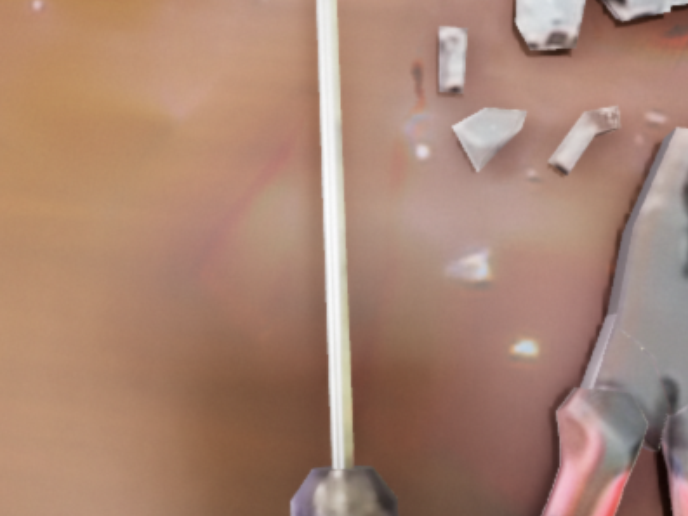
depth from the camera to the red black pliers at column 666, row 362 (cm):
19.3
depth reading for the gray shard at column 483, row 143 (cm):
21.1
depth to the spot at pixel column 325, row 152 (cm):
16.0
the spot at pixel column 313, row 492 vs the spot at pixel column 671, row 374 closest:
spot at pixel column 313, row 492
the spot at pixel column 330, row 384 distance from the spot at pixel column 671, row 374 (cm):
9.2
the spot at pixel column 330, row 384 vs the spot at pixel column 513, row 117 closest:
spot at pixel column 330, row 384
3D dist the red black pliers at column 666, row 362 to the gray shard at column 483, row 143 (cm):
7.2
